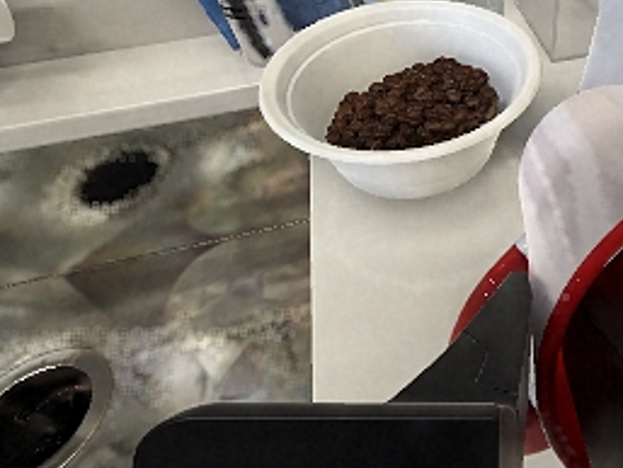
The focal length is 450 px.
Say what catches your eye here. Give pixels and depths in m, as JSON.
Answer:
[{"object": "white bowl", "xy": [350, 64], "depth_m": 0.302}]

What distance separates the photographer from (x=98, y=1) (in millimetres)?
433

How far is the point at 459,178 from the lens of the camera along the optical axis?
24.1 centimetres

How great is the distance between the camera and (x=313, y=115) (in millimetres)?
286

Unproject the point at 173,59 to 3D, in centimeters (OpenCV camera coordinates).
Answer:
(-9.4, -14.8, 43.3)

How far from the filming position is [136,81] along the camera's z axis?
424mm

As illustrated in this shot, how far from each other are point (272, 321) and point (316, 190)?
0.196m

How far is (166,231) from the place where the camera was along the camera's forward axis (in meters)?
0.521

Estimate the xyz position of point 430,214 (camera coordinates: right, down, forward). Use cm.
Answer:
(7.1, -1.2, 24.8)

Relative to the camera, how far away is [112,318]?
52.3cm

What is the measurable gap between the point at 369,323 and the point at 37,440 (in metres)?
0.402

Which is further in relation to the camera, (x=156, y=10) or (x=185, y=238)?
(x=185, y=238)

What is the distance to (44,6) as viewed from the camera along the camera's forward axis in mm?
441

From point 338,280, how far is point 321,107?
0.114 meters

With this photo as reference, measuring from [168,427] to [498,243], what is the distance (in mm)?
210

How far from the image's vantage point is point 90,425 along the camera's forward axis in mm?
464
